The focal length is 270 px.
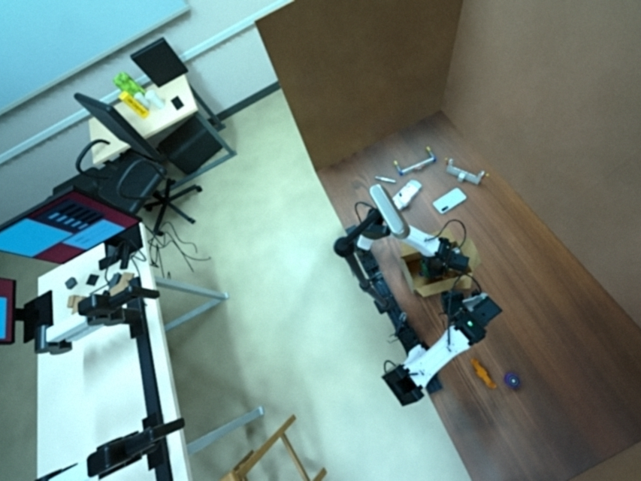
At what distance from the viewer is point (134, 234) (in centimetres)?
166.8

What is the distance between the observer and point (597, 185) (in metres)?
0.821

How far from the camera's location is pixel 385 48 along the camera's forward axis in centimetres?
104.1

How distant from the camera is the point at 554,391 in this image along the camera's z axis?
92.8 cm

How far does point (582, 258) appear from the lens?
3.344ft

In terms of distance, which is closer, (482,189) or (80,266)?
(482,189)

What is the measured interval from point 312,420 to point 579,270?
171.4cm

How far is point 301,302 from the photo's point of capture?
2.064 meters

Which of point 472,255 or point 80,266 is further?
point 80,266

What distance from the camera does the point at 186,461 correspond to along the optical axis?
1.180 meters

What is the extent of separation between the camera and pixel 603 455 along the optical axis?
83.9 cm

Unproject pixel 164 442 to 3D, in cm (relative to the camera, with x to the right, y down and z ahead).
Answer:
(-65.6, 86.3, 119.5)

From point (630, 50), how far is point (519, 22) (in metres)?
0.345

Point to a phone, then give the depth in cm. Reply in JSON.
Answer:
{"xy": [452, 196], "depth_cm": 126.7}

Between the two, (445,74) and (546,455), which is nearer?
(546,455)

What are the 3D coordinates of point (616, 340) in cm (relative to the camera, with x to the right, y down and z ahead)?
(111.4, 37.2, 92.6)

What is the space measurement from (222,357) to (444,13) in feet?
7.857

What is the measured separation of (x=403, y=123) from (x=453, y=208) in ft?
1.835
